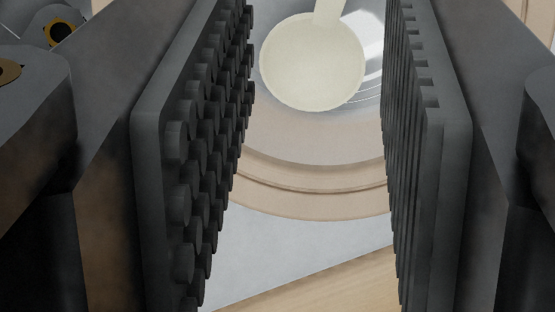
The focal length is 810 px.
| the beige spoon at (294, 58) lateral position vs fingertips | 1.0cm to the left. |
| fingers to the beige spoon forward along the approach axis | 11.2cm. |
| the surface at (241, 224) in-plane gripper correction | 2.7cm to the left and 9.6cm down. |
| the surface at (241, 224) distance from viewpoint | 24.7cm. |
| Image-frame vertical shift to point the fingers at the beige spoon | Down. |
